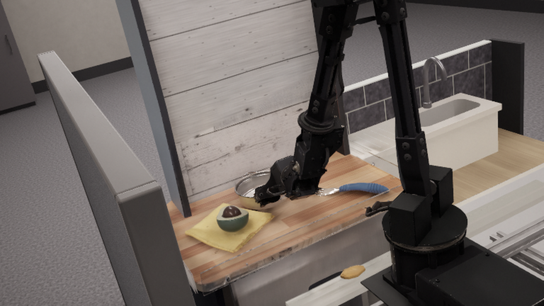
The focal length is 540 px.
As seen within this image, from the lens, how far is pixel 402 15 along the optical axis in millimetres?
557

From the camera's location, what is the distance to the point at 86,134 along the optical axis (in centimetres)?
72.1

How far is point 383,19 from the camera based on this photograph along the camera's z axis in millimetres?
559

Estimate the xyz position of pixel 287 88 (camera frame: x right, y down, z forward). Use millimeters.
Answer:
(29, -121, 1027)

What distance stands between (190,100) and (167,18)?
0.144 meters

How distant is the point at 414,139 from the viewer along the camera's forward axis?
1.956 feet

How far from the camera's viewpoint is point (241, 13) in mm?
943

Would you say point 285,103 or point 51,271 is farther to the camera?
point 51,271

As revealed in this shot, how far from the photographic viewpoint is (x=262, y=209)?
0.930 metres

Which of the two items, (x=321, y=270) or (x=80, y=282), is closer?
(x=321, y=270)

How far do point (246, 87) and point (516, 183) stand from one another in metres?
0.586

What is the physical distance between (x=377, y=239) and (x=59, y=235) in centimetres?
172.6

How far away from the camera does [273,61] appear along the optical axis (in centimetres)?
99.9

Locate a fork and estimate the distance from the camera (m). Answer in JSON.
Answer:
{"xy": [379, 188], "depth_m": 0.905}

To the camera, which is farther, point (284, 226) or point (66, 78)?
point (66, 78)

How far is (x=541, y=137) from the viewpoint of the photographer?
2310 millimetres

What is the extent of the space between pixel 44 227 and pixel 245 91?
5.633ft

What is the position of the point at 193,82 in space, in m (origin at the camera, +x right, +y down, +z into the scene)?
(-0.135, -0.122, 0.937)

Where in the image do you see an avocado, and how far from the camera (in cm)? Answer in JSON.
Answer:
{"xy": [232, 216], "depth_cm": 84.9}
